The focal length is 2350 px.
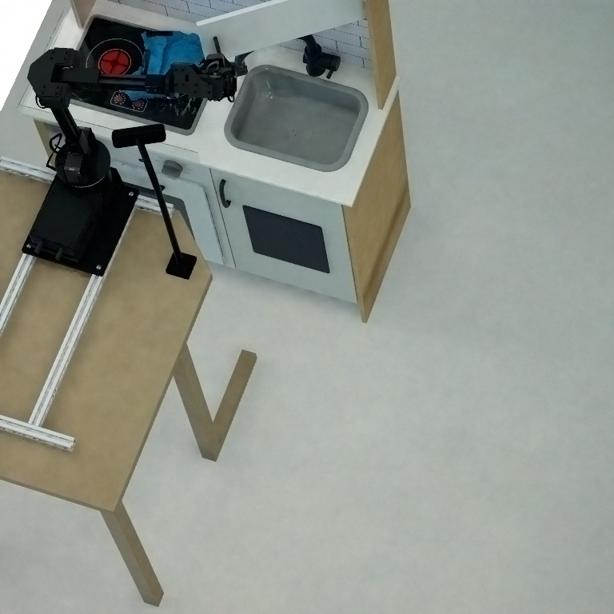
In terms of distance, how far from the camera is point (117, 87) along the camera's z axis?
3.892 metres

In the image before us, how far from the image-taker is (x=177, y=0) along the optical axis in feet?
14.457

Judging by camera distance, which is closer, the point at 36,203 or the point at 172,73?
the point at 172,73

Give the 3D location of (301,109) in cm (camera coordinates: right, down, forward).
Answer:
(-1.0, -37.3, 443.2)

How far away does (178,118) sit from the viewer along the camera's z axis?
14.347ft

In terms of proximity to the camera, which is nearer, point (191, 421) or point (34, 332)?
point (34, 332)

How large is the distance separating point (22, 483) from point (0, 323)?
301mm

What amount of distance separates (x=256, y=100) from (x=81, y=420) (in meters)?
0.744

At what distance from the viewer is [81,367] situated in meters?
4.138

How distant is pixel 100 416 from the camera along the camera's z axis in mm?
4095

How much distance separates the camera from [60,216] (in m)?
4.169

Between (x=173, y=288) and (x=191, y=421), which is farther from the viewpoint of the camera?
(x=191, y=421)

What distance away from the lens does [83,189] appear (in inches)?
164.66

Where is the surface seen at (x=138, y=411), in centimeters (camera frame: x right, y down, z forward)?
(-29.3, 18.2, 409.3)

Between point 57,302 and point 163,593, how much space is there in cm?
68.0

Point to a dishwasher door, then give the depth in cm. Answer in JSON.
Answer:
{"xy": [256, 233], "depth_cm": 453.1}

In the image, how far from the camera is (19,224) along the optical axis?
4271mm

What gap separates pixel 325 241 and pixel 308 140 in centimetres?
19.9
